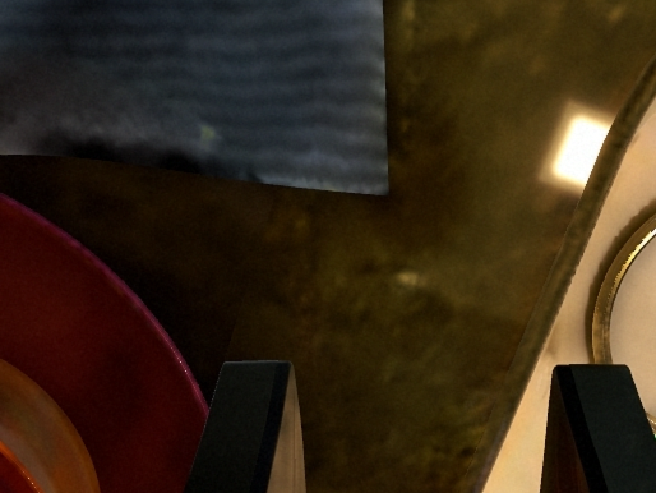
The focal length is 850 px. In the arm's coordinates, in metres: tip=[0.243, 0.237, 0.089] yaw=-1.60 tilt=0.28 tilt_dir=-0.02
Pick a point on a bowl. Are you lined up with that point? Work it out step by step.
Bowl: pixel (65, 477)
Going straight down, the gripper lands at: (417, 197)
Offset right in the image: about -0.084 m
Offset up in the image: about -0.061 m
Image right, in the arm's axes = (cos(yaw), sin(yaw)) = (cos(-1.60), sin(-1.60)) = (-0.029, -1.000)
Image up, in the arm's axes = (-sin(yaw), cos(yaw)) = (1.000, -0.029)
Move = offset right * image right + offset up * image up = -0.084 * (-0.029, -1.000) + (-0.061) * (1.000, -0.029) = (-0.059, 0.086) m
Goal = tip + move = (0.243, 0.237) + (-0.059, 0.086) = (0.184, 0.323) m
Distance to move = sqrt((-0.059)^2 + 0.086^2) = 0.104 m
Lined up (within 0.02 m)? 0.104 >= 0.02, so no
